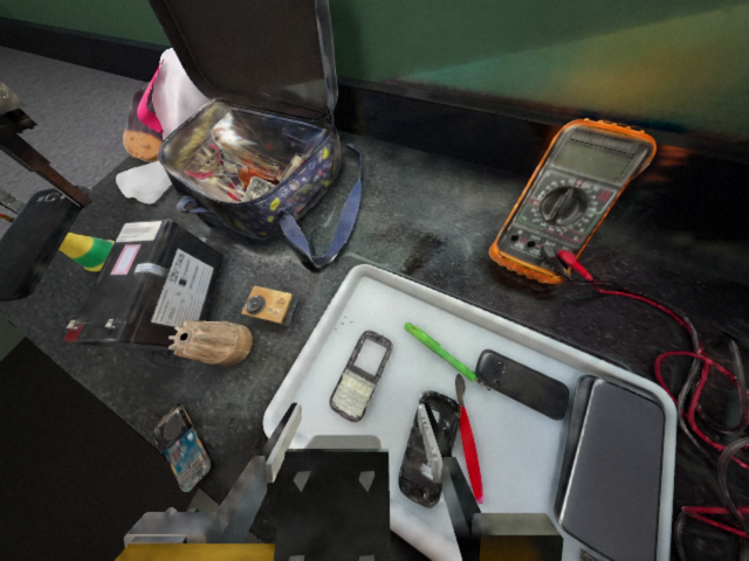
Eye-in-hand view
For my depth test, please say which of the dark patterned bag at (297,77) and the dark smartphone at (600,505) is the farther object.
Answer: The dark patterned bag.
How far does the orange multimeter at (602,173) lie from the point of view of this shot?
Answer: 24.4 centimetres.
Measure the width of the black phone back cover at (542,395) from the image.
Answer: 4.2 centimetres.
